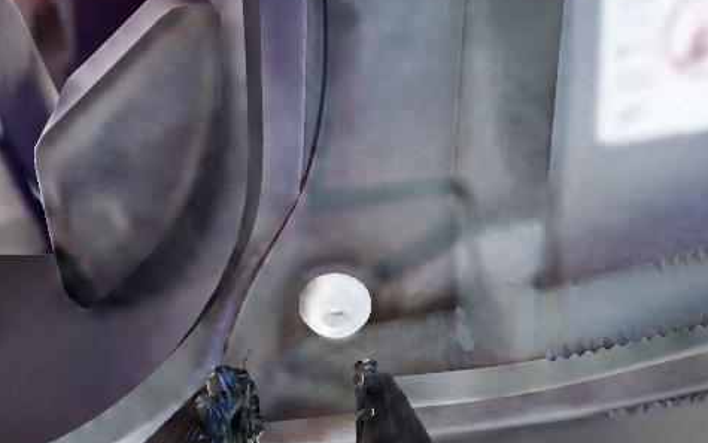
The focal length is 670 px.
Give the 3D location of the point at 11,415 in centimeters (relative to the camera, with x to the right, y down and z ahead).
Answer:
(-6.5, 3.7, 12.6)

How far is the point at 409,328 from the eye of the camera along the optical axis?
0.108 metres

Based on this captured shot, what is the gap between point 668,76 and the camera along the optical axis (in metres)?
0.086

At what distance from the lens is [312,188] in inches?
3.86

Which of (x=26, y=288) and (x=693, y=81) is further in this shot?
(x=26, y=288)

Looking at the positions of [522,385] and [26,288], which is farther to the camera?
[26,288]

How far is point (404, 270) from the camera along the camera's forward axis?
0.347ft

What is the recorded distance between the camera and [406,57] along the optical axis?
0.304 ft

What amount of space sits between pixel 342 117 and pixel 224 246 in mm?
31

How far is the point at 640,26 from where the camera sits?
8.2 centimetres

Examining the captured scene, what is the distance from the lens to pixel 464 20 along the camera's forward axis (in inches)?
3.58

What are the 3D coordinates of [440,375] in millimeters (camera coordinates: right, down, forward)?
(13, 23, 99)

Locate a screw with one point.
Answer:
(339,309)

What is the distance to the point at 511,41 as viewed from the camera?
8.7 cm

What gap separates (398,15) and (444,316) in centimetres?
4.8

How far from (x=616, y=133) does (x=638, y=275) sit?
0.025m

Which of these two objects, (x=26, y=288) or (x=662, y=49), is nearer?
(x=662, y=49)
